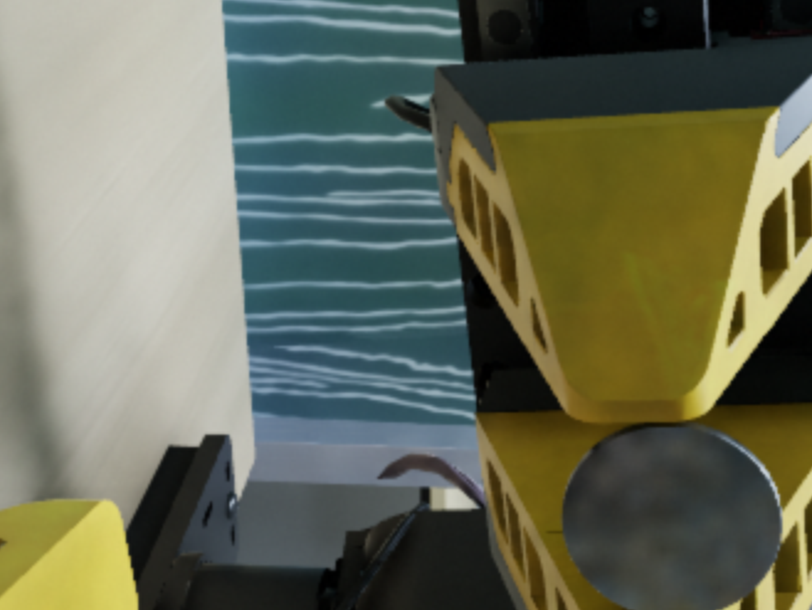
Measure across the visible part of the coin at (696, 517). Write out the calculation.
Real size ≈ 2.4 cm
Endpoints: (563, 517), (781, 517)
Size in pixels = 781 - 563 = 218 px
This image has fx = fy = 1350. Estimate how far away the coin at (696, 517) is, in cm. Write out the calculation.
Depth = focal length × real size / size in pixels = 1350 × 2.4 / 218 = 14.9 cm
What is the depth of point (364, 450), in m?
0.813
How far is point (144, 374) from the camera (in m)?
0.569
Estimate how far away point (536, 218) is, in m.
0.157
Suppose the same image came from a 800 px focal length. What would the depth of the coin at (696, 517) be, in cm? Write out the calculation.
Depth = focal length × real size / size in pixels = 800 × 2.4 / 218 = 8.8 cm
